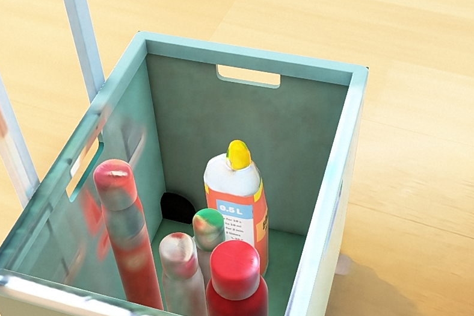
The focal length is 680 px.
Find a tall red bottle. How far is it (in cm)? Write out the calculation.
Location: (130, 254)
Opposite edges: (116, 261), (152, 252)
Apparent size = √((152 - 116)² + (261 - 252)²) = 37 px
Actual size ≈ 4.5 cm
Depth = focal length × actual size / apparent size = 680 × 4.5 / 37 = 82.7 cm
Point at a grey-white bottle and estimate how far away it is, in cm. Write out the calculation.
Location: (186, 295)
Opposite edges: (161, 281), (203, 276)
Apparent size = √((203 - 161)² + (281 - 276)²) = 42 px
Actual size ≈ 5.1 cm
Depth = focal length × actual size / apparent size = 680 × 5.1 / 42 = 82.6 cm
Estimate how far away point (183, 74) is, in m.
0.89
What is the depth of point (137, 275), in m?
0.83
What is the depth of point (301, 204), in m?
1.01
